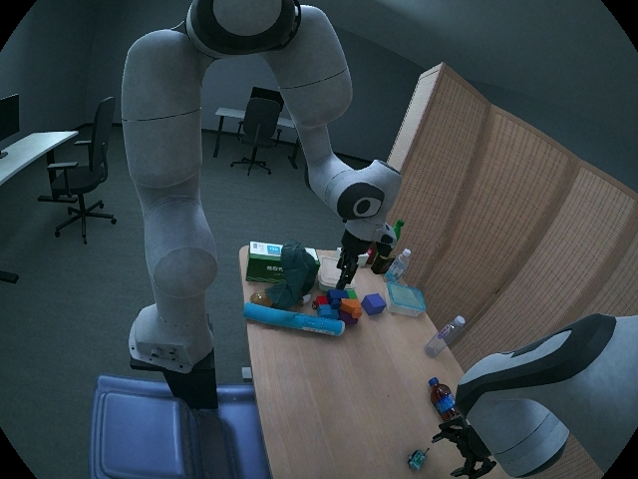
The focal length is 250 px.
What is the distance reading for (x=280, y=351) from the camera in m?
0.632

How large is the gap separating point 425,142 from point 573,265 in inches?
40.97

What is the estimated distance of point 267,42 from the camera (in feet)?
0.661

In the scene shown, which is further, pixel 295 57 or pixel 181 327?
pixel 181 327

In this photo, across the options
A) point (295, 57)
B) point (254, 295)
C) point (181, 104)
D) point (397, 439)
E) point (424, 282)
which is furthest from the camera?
point (424, 282)

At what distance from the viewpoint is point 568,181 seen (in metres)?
0.908

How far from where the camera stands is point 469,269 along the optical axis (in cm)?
140.0

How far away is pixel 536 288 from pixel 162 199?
5.527 ft

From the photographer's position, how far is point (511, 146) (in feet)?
3.527

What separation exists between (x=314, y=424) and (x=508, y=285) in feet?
4.728

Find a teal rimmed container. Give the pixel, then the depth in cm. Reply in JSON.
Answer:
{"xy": [412, 295], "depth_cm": 92.0}

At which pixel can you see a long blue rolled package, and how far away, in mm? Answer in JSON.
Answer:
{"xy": [314, 324], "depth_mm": 697}

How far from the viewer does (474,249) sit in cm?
135.2

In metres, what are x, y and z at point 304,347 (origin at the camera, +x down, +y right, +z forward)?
(0.301, -0.040, 0.665)

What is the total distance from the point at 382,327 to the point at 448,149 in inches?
36.72

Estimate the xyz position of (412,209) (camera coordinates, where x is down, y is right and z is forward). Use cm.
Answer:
(-16.0, 49.0, 127.2)

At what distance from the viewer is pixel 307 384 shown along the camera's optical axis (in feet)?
1.872

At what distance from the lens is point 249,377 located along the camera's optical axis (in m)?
1.192

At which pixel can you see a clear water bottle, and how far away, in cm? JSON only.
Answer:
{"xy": [395, 267], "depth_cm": 99.0}

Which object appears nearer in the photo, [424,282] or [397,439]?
[397,439]
